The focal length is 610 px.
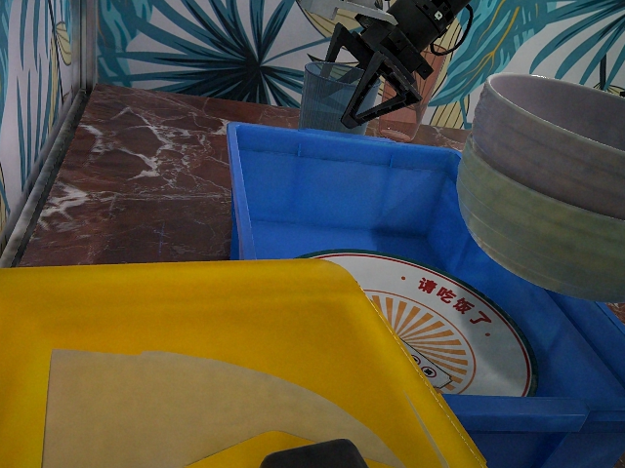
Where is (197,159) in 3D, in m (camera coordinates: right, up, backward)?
(-0.139, 0.090, -0.732)

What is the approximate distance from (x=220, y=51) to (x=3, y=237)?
0.518 m

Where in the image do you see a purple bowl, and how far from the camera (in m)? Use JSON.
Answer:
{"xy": [576, 146], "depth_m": 0.296}

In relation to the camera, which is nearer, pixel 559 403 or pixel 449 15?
pixel 559 403

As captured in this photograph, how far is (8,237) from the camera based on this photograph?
590 millimetres

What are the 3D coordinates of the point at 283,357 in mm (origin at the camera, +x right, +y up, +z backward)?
(-8, -36, -176)

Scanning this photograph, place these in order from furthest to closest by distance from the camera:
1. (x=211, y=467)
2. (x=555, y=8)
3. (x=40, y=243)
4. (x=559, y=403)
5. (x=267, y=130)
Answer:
(x=555, y=8) → (x=267, y=130) → (x=40, y=243) → (x=559, y=403) → (x=211, y=467)

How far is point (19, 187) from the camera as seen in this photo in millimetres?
623

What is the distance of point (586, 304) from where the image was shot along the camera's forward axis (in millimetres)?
414

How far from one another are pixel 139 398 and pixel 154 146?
625mm

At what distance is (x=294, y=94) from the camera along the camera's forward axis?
1.031 meters

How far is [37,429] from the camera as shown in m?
0.139

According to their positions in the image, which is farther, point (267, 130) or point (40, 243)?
point (267, 130)

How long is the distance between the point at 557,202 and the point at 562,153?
25mm

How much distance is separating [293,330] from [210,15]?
852mm

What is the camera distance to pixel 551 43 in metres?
1.069

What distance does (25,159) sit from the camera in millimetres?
647

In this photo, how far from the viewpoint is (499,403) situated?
0.992 ft
